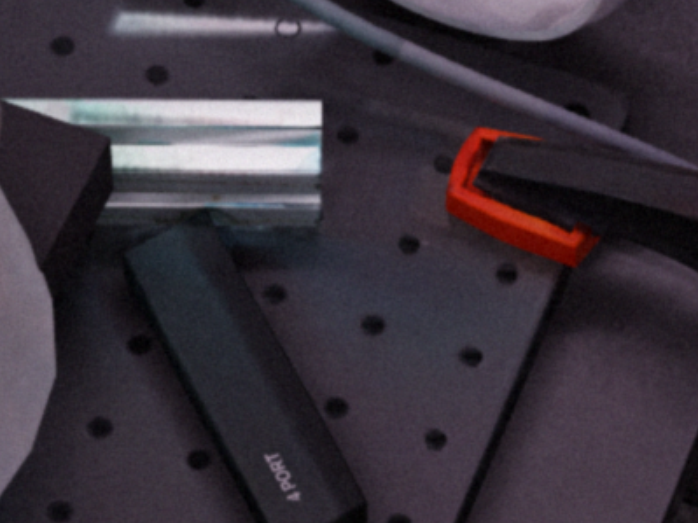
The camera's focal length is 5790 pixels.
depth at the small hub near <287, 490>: 1.4 m
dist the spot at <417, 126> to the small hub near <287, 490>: 0.1 m
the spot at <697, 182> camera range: 1.4 m
